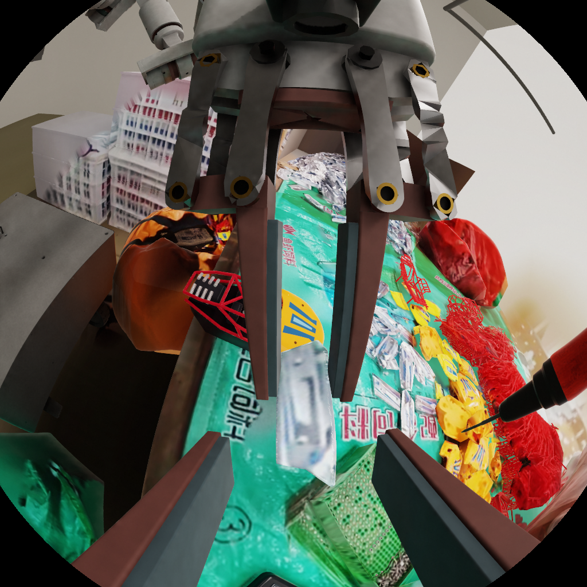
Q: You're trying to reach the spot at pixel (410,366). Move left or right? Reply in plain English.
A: Relative to the end effector, the spot at pixel (410,366) falls on the right.
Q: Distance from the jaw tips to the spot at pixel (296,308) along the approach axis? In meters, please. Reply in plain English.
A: The axial distance from the jaws to the spot at pixel (296,308) is 0.137m.
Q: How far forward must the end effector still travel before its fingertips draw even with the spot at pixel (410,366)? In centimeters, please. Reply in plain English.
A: The spot at pixel (410,366) lies ahead of the gripper tips, along the gripper axis, by 22.5cm.
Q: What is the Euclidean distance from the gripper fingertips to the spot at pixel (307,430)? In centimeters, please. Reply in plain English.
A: Measured at the fingertips, my distance to the spot at pixel (307,430) is 1.6cm.
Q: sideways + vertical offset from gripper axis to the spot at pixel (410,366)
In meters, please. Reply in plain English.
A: The sideways and vertical offset from the gripper's axis to the spot at pixel (410,366) is 0.151m right and 0.023m down.
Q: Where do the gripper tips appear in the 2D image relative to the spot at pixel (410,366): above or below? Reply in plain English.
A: In the 2D image, the gripper tips are below the spot at pixel (410,366).
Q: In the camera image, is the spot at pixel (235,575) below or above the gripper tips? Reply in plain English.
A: In the camera image, the spot at pixel (235,575) is below the gripper tips.
